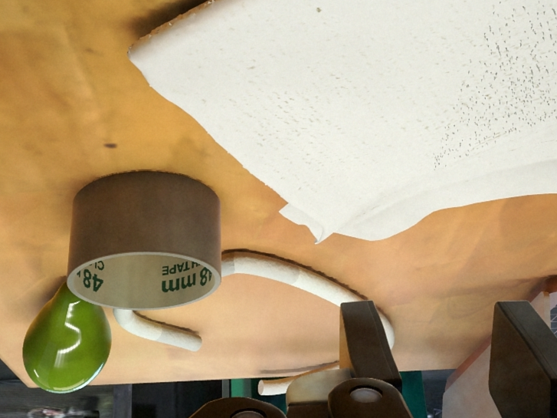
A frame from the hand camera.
Input: Depth reading at the tape roll at (152, 232)?
Output: 42.0 centimeters, roughly.
Input: Does the green fruit at (85, 335) appear closer to the camera than the surface at (422, 362) in this picture?
Output: Yes
Input: Which is nearer to the camera, would you say: the surface at (542, 51) or the surface at (480, 199)?
Output: That would be the surface at (542, 51).
Input: Which lies at the greater depth: the white cord at (281, 273) or the surface at (525, 337)?
Output: The white cord at (281, 273), by depth.
